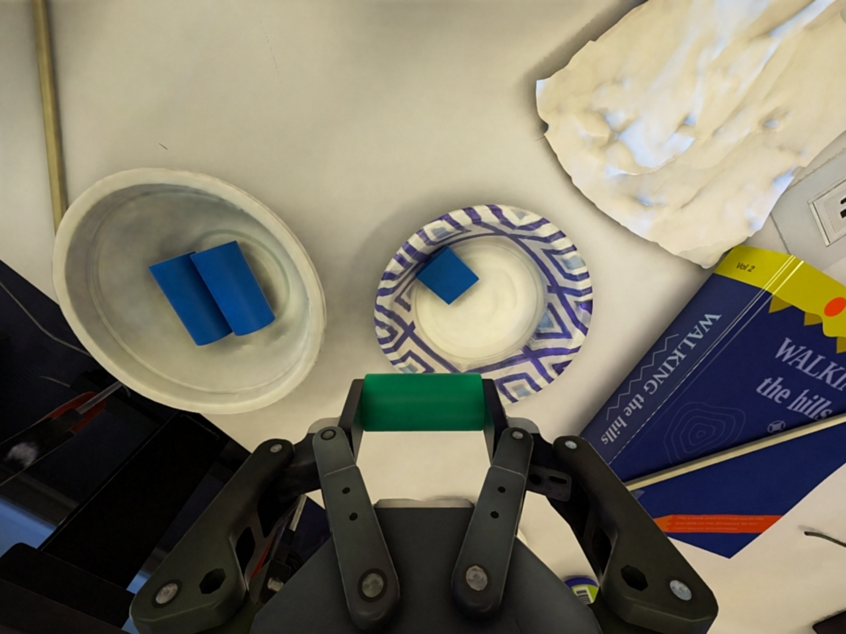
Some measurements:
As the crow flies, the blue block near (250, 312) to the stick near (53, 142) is 16.1 centimeters.
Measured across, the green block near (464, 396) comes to 2.8 centimeters.
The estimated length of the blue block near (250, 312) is 6.0 centimeters.
